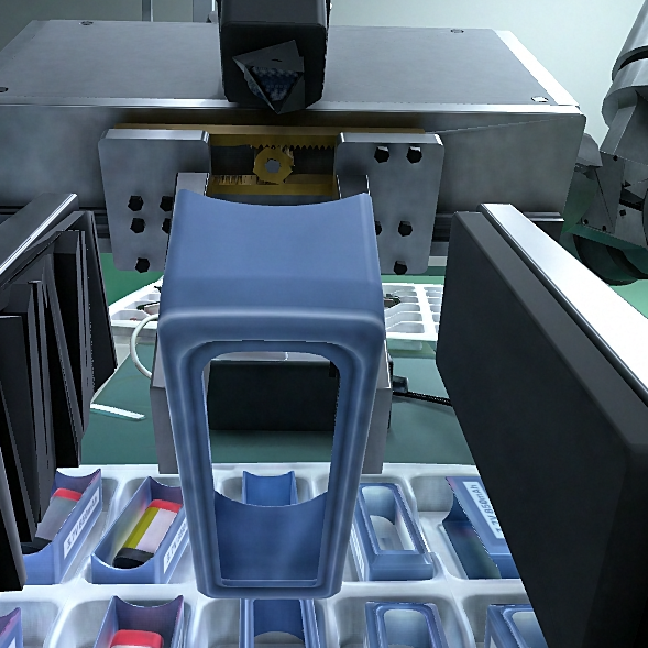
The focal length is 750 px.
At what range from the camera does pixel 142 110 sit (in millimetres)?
190

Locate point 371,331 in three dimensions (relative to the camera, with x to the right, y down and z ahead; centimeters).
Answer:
(0.5, 0.1, 8.7)

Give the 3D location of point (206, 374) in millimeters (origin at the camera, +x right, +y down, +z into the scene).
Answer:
(-23, 10, 146)

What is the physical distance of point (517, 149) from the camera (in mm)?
202

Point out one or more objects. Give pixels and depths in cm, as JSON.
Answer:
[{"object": "empty housing", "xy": [380, 623], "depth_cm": 26.3}, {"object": "blue housing", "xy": [259, 621], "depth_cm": 28.4}]

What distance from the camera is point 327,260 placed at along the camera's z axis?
0.090 m

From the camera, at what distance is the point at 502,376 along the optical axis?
64 mm

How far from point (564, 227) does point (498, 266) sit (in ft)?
1.413

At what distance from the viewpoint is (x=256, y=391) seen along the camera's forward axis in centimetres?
50.8

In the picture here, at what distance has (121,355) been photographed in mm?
699

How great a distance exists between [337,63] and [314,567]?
0.486ft

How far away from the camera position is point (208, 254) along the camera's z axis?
0.293 feet

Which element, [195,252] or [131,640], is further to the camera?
[131,640]

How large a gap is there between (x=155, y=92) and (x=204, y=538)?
0.125 metres

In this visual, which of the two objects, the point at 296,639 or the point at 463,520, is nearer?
the point at 296,639

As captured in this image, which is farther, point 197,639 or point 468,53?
point 197,639

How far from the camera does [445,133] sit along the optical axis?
0.200 metres

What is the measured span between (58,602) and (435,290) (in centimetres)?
79.4
